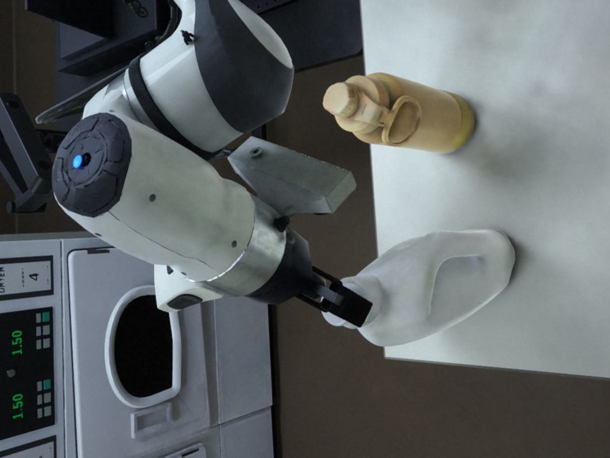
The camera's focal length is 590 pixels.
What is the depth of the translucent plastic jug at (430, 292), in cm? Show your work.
Actual size: about 11.9 cm
Edge pixels: (409, 238), (445, 328)
Apparent size = sqrt((445 - 409)^2 + (328 - 238)^2) = 97 px
Depth = focal length * actual size / apparent size = 590 * 11.9 / 97 = 72.4 cm
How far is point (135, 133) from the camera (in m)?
0.384
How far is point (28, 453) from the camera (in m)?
1.605
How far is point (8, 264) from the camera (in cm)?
161.5
